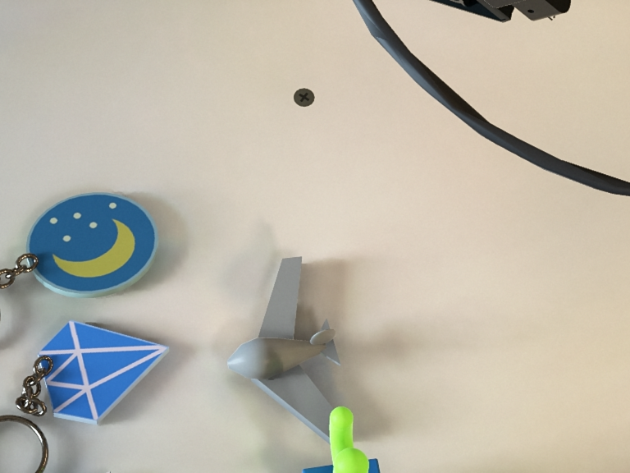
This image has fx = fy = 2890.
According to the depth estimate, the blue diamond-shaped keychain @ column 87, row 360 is one thousand forty-five millimetres from the camera.
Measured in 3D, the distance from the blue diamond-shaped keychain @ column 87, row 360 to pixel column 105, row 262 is thirty-nine millimetres.
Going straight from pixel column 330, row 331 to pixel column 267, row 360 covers twenty-five millimetres.
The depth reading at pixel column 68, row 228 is one thousand sixty-eight millimetres.
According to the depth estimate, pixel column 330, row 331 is one thousand thirty-seven millimetres from the camera.
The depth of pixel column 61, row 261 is one thousand sixty-two millimetres.
